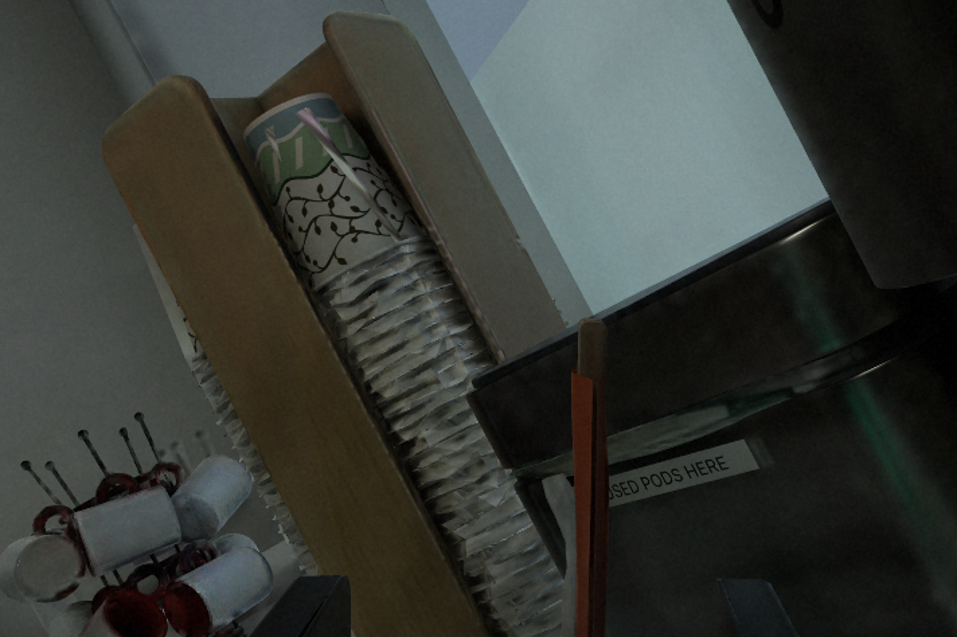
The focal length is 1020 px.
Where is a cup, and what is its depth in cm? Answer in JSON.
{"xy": [293, 186], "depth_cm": 61.3}
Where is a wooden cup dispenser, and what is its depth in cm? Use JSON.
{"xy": [324, 480], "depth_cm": 63.2}
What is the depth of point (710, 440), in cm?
35.7
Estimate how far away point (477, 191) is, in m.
0.69
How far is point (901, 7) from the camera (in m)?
0.13
